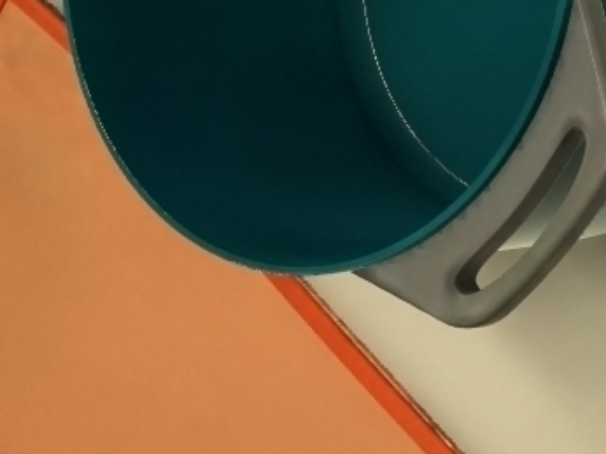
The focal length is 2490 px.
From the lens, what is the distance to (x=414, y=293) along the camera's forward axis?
1.355 feet

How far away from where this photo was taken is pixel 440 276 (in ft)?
1.343

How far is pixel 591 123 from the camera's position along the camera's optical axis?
388mm

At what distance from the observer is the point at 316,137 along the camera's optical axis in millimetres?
496

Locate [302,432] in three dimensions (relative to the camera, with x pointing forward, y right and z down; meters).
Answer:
(0.533, 0.000, 0.044)

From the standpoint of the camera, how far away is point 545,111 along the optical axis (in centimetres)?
39.5

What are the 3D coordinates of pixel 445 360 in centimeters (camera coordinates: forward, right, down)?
(51.1, 2.9, 2.7)

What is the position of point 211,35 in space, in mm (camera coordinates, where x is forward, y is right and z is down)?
(487, -18, -37)

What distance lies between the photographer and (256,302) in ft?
1.772

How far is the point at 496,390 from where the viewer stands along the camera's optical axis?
0.503 m

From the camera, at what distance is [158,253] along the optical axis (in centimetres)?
55.8

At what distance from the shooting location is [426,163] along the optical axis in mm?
508
